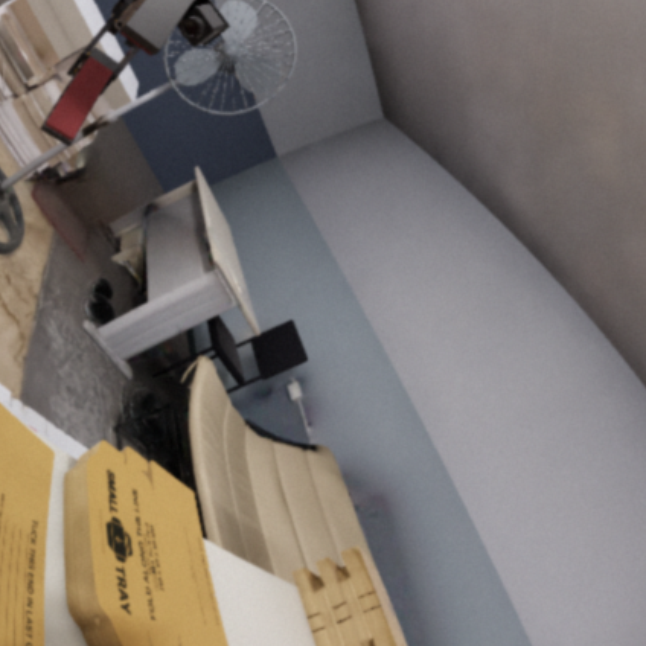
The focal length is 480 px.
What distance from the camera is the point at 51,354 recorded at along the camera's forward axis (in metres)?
1.710

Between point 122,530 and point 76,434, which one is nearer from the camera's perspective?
point 122,530

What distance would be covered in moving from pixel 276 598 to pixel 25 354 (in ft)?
4.332

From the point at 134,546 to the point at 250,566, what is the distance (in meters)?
0.404

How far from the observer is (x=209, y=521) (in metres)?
1.490

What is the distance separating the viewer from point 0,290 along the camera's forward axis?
151.6 centimetres

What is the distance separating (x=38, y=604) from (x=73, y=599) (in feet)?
0.267

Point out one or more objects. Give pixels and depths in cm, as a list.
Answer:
- grey pedestal fan (195, 66): 146.3 cm

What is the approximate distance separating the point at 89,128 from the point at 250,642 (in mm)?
1734

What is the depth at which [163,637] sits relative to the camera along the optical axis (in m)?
0.342

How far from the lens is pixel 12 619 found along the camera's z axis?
19.9 centimetres

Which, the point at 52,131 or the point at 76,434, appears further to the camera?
the point at 76,434

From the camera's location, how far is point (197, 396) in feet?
6.090

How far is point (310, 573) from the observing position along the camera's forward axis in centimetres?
95.9

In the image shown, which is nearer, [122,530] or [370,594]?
[122,530]

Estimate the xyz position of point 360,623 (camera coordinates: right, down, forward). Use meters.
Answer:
(0.071, 0.595, 0.826)

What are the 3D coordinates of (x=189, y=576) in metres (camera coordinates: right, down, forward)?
(-0.146, 0.267, 0.452)

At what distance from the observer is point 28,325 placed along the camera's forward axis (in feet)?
5.322
